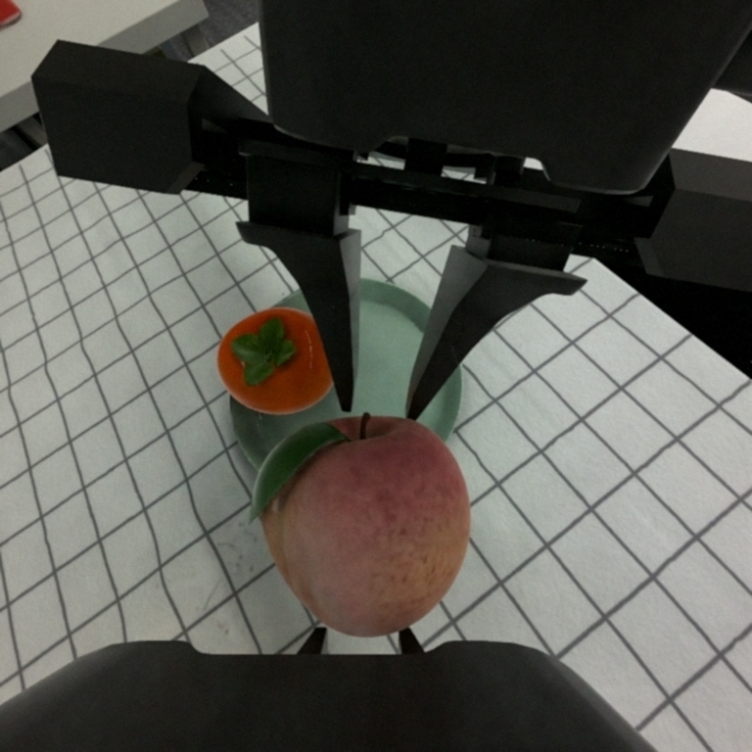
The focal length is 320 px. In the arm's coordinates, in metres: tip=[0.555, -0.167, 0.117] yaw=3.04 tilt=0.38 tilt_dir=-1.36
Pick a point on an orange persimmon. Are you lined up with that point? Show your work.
Orange persimmon: at (272, 355)
Going straight down, the gripper lands at: (389, 563)
Gap right in the image ≈ -0.075 m
Gap up in the image ≈ 0.136 m
Image right, in the arm's axes = (cos(yaw), sin(yaw)) = (cos(3.04), sin(3.04)) = (-0.995, 0.101)
Image up, in the arm's axes = (-sin(yaw), cos(yaw)) = (-0.101, -0.995)
Move = gap right × image right + gap up × image up = -0.075 × (-0.995, 0.101) + 0.136 × (-0.101, -0.995) = (0.061, -0.143) m
Goal = tip + move = (0.555, -0.167) + (0.061, -0.143) = (0.616, -0.310) m
Distance to move = √(0.061² + (-0.143)²) = 0.155 m
Lined up (within 0.02 m)? 0.155 ≥ 0.02, so no
